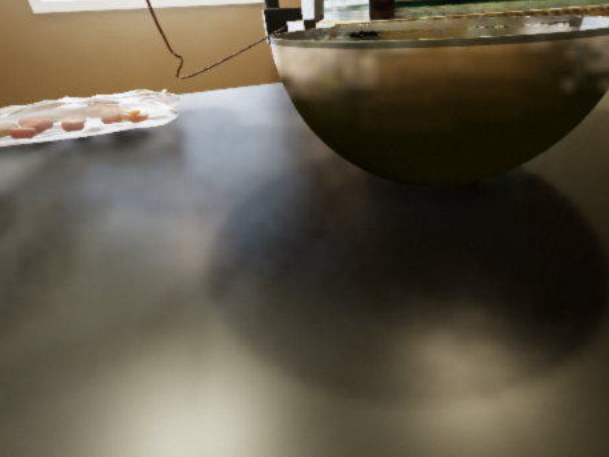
[request] How far does the small metal bowl near 401,73 lie from the point of view of this shot in cm? Just the number.
[reply] 6.9
[request] How far from the point at 507,316 is the small metal bowl near 401,73 in cm? Just the number.
[reply] 6.3
[request] Under 10 centimeters from the camera, the point at 309,63?
[reply] Yes
